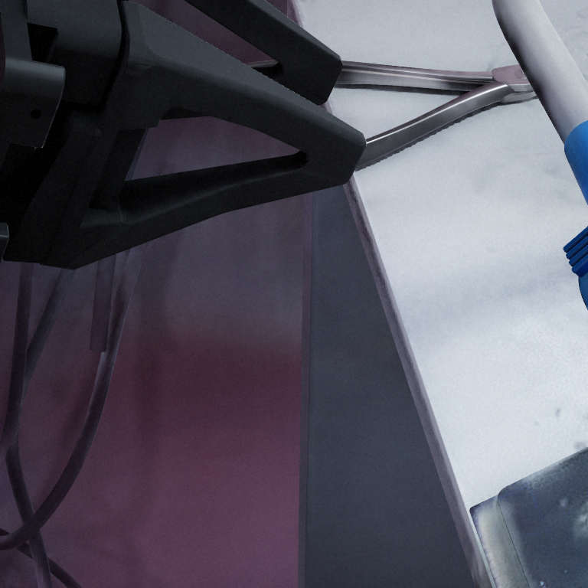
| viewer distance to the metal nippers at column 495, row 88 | 22.1 in |
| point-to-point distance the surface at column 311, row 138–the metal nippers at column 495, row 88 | 3.0 in |
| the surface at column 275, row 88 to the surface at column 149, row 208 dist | 1.6 in |
